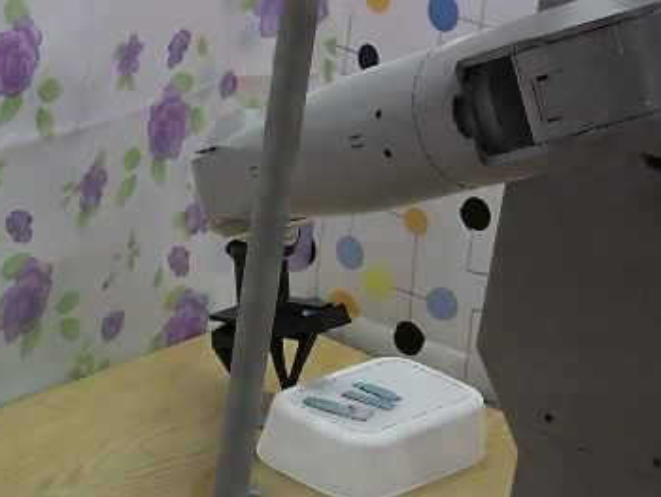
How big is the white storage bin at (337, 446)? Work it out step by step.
Physical size: about 24.9 cm
Opposite edges: (268, 466), (481, 395)
Size in the image = sqrt((481 - 268)^2 + (466 - 395)^2) = 225 px
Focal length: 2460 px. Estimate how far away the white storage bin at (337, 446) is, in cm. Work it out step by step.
Distance = focal length * physical size / size in the image = 2460 * 24.9 / 225 = 272.2 cm
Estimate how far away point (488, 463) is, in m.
2.627
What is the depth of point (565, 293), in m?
2.017
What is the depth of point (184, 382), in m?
2.716
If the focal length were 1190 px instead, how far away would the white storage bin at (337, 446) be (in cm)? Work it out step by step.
Distance = focal length * physical size / size in the image = 1190 * 24.9 / 225 = 131.7 cm
